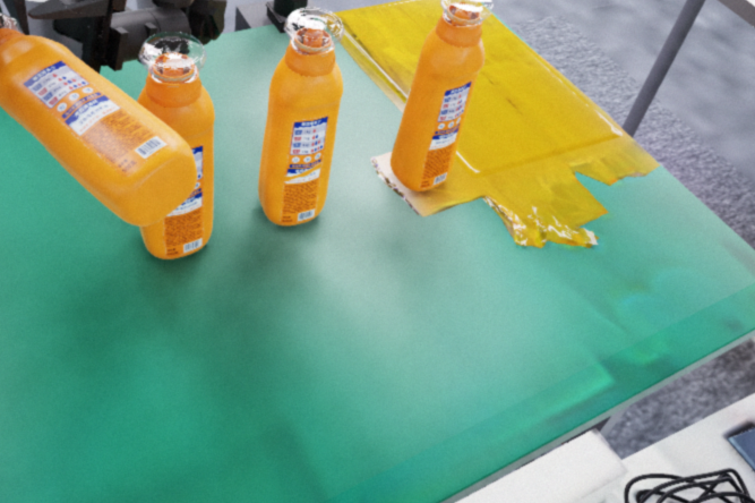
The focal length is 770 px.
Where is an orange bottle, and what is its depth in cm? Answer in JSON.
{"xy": [129, 154], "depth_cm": 65.0}
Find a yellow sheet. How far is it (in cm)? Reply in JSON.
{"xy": [522, 163], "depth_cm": 114.8}
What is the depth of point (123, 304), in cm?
87.3
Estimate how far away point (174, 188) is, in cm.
67.2
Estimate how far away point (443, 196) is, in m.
1.074
